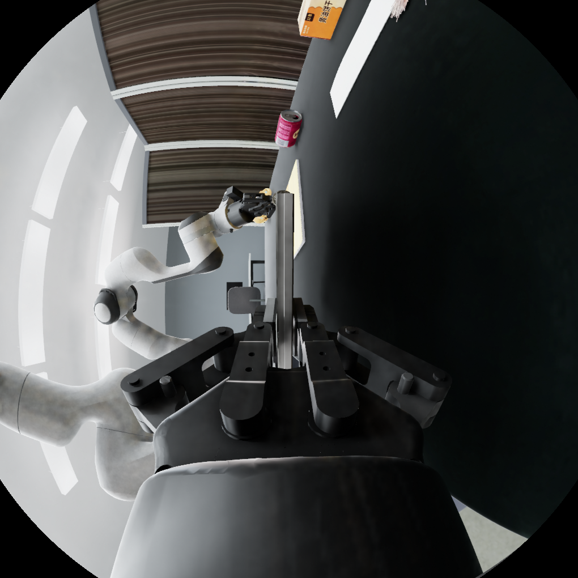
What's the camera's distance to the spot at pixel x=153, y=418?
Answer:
64 mm.
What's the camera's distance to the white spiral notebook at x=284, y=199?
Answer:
108 mm.
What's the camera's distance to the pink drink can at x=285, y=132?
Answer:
459 mm.
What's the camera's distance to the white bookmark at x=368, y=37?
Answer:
144 mm.
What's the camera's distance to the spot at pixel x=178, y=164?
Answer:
1174 mm.
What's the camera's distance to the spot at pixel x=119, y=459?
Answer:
234 mm.
